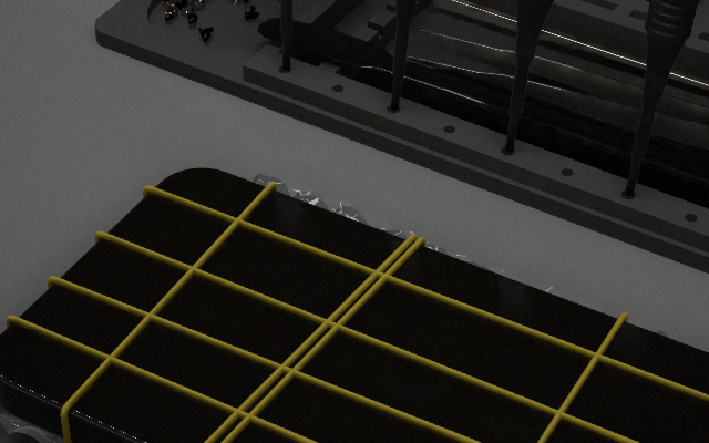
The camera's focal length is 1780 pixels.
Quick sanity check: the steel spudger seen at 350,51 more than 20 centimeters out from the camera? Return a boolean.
true
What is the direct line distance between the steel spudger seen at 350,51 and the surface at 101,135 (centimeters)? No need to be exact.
~6 centimeters
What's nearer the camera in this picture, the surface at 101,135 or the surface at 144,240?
the surface at 144,240
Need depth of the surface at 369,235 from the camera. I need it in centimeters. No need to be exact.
~36 centimeters
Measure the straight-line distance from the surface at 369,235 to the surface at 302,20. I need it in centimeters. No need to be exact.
~10 centimeters
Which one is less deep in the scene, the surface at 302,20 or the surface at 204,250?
the surface at 204,250
